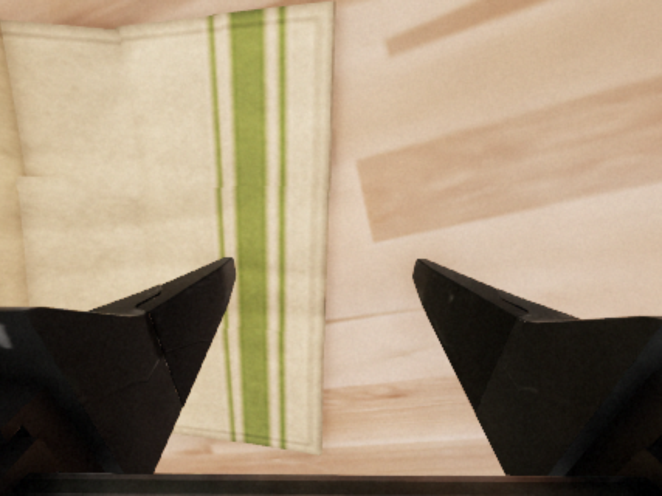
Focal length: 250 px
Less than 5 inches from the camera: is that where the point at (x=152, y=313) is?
Yes
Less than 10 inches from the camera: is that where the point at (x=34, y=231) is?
Yes
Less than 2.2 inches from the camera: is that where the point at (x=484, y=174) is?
No
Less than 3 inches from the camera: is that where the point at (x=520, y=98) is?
No
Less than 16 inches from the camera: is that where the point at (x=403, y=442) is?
Yes
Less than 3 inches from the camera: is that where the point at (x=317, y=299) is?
No
